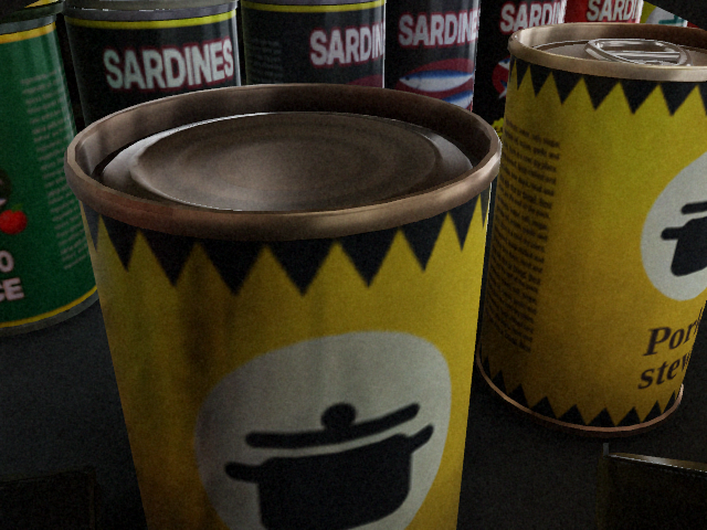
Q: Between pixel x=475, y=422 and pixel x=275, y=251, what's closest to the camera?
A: pixel x=275, y=251
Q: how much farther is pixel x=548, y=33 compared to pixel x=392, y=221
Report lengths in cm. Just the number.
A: 9.7
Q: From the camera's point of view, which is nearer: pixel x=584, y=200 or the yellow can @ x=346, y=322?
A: yellow can @ x=346, y=322
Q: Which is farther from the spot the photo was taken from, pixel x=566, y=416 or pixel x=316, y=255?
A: pixel x=566, y=416
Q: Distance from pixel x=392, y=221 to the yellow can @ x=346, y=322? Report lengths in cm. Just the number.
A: 1.2
